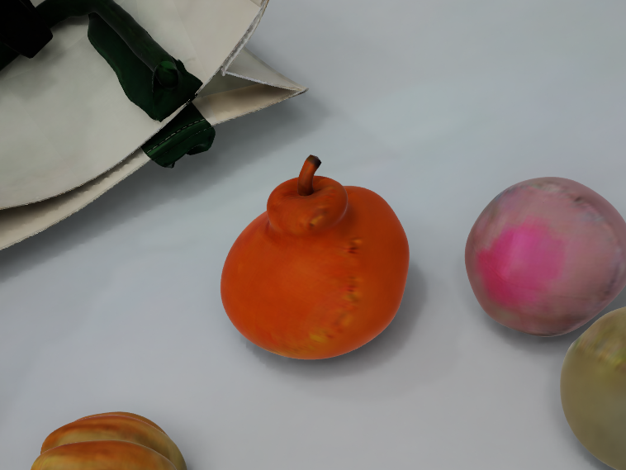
Measured from the camera, the pink round food at (539,250) is 41.4 centimetres away.
Between the orange at (327,277) and the spot at pixel (544,262), the distance is 9.2 centimetres.
Between the spot at pixel (70,23) and the spot at pixel (374,315), the more distant from the lens is the spot at pixel (70,23).
Measured from the camera, the orange at (327,277) is 43.3 centimetres away.
From the viewpoint of this photo, the spot at pixel (98,164) is 56.1 centimetres away.
